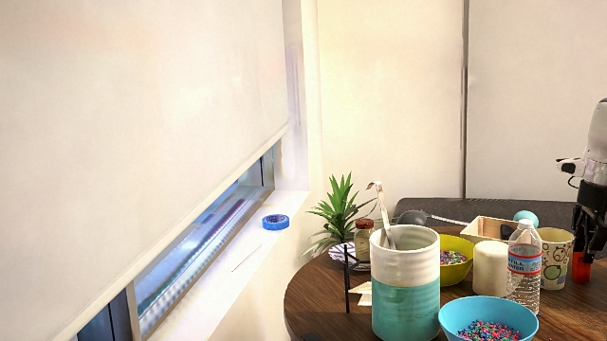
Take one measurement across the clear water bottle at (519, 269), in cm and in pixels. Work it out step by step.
True size ≈ 6.1 cm
Opposite edges: (507, 269), (540, 271)
Size in pixels = √((540 - 507)² + (271 - 269)²) = 33 px
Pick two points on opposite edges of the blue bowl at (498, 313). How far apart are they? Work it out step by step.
True size ≈ 17.5 cm
Opposite edges: (438, 318), (537, 318)
Size in pixels = 537 - 438 = 99 px
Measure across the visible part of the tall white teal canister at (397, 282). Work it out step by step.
True size ≈ 12.7 cm
Opposite edges: (371, 282), (439, 282)
Size in pixels = 439 - 371 = 68 px
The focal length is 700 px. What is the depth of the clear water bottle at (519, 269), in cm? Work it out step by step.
Depth = focal length · true size / size in pixels = 700 · 6.1 / 33 = 129.4 cm
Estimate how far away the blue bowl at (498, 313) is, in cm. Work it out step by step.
Depth = focal length · true size / size in pixels = 700 · 17.5 / 99 = 123.7 cm
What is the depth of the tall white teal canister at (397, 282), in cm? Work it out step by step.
Depth = focal length · true size / size in pixels = 700 · 12.7 / 68 = 130.7 cm
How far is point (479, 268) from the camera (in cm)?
146.5
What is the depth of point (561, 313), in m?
1.392
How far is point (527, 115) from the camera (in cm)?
275.4
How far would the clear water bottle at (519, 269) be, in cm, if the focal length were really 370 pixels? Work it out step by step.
Depth = focal length · true size / size in pixels = 370 · 6.1 / 33 = 68.4 cm
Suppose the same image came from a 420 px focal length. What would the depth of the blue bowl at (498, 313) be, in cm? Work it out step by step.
Depth = focal length · true size / size in pixels = 420 · 17.5 / 99 = 74.2 cm
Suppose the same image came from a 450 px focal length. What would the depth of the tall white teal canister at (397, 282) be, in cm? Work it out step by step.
Depth = focal length · true size / size in pixels = 450 · 12.7 / 68 = 84.0 cm
